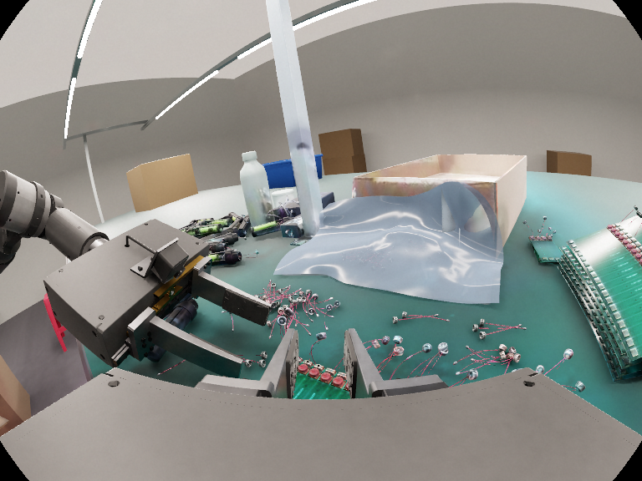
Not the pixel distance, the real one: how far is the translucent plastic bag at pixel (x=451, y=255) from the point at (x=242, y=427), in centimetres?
32.0
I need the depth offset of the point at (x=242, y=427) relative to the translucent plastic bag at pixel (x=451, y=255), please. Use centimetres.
-25.7
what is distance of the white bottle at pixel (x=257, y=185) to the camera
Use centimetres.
58.1
